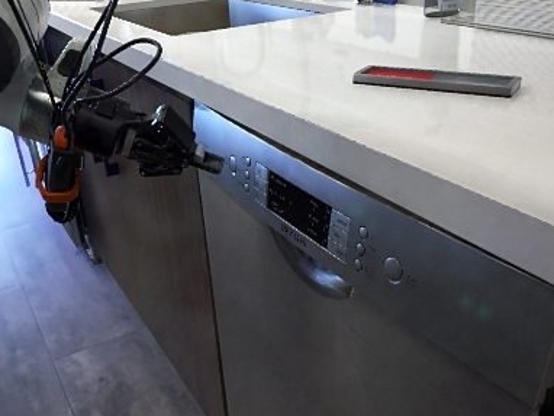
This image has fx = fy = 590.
Operator: Find how much deeper point (332, 150) is than point (437, 257) in this image.
Robot: 0.1m
Operator: Depth reading at point (277, 18)?
A. 1.5m B. 0.5m C. 0.7m D. 1.0m
Robot: A. 1.5m
Operator: Camera distance of point (148, 357)?
A. 0.9m B. 1.6m
Robot: B. 1.6m
Operator: How far is point (213, 306) from where the picture was taken?
A. 0.5m B. 0.3m C. 1.0m
Robot: C. 1.0m
Operator: Check: point (135, 241) nearer than 0.9m to camera?
A. Yes B. No
Robot: B. No
